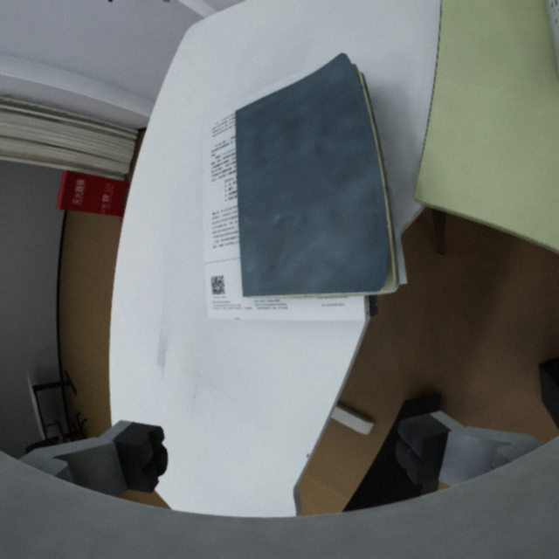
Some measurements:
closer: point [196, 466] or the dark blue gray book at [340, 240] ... the dark blue gray book at [340, 240]
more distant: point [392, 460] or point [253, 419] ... point [392, 460]
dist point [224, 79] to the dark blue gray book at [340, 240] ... 15 inches
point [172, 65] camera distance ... 19 inches
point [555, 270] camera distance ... 23 inches
